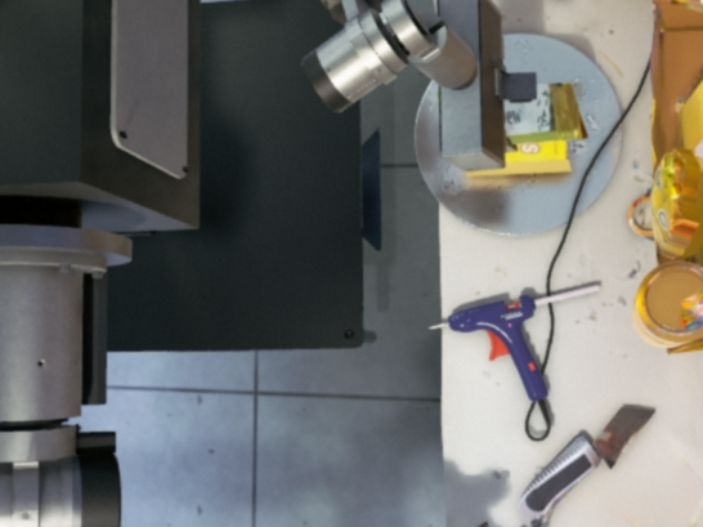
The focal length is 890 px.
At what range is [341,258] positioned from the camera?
1225 mm

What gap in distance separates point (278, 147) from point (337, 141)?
0.278 ft

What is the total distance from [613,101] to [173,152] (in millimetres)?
577

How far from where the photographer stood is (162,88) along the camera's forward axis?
0.732 metres

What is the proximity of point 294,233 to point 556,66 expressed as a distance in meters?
0.414

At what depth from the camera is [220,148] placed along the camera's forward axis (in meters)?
1.272

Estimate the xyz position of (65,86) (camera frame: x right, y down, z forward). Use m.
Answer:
(-0.192, -0.118, 0.605)

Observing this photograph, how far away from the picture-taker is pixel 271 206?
125.0 centimetres

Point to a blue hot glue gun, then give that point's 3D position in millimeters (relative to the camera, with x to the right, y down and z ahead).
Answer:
(479,317), at (152, 64, 1059)

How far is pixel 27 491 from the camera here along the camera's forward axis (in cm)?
64.3

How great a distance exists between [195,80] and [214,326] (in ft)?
1.641

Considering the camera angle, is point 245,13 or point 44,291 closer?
point 44,291

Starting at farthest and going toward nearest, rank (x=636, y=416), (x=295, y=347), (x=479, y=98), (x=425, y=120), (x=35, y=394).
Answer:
(x=295, y=347) → (x=425, y=120) → (x=636, y=416) → (x=479, y=98) → (x=35, y=394)

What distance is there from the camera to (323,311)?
4.009 ft

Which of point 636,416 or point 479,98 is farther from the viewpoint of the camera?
point 636,416

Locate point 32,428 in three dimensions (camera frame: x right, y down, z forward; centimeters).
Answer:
(-23.4, 12.1, 65.9)

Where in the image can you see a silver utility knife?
(536, 499)

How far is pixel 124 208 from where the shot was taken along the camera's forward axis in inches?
27.63

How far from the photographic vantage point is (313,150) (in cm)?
124.8
